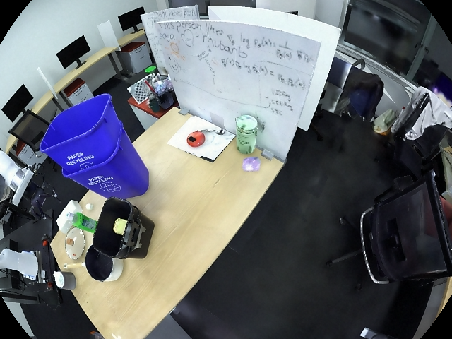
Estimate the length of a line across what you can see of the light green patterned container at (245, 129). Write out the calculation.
Actual size ≈ 8.4 cm
Edge pixels: (236, 135), (256, 134)
Size in pixels = sqrt((256 - 236)^2 + (135 - 134)^2) = 20 px
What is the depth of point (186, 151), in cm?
83.5
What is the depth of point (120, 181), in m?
0.59
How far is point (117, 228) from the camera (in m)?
0.53
